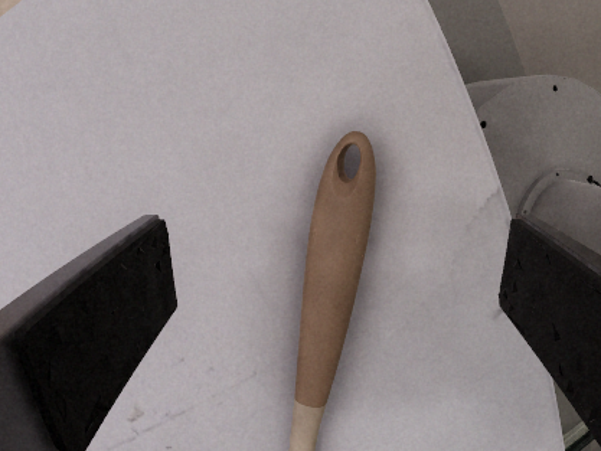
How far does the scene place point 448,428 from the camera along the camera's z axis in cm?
21.0

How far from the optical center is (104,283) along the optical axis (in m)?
0.06

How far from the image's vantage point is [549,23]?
31.57 inches

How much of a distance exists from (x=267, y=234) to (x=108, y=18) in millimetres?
109

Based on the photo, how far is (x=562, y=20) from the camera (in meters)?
0.81

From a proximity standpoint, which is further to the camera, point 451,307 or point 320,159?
point 451,307

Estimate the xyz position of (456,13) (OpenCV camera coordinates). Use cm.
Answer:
(32.1, -46.4, 76.7)

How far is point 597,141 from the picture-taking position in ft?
1.93

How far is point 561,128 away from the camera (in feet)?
1.87

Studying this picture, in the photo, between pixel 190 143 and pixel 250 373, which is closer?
pixel 190 143

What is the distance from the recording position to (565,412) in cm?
113.6

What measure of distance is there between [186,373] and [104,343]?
0.12 meters

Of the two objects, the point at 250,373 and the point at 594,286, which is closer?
the point at 594,286

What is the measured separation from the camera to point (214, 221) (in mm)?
162

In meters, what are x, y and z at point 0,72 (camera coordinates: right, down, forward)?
(-0.126, -0.063, 0.133)

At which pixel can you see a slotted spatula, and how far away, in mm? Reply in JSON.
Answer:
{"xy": [336, 278], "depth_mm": 155}

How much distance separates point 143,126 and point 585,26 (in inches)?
45.37

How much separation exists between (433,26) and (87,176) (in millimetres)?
154
